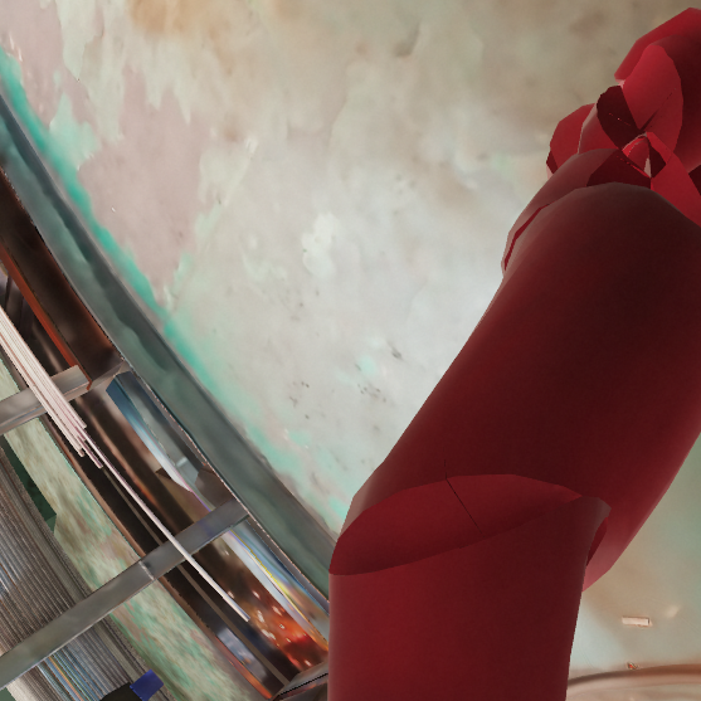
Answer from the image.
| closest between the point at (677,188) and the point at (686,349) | the point at (686,349) |
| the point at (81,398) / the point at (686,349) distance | 187.0 cm |
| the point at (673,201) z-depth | 20.4 cm |
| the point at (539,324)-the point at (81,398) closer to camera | the point at (539,324) |
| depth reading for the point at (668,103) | 22.3 cm |
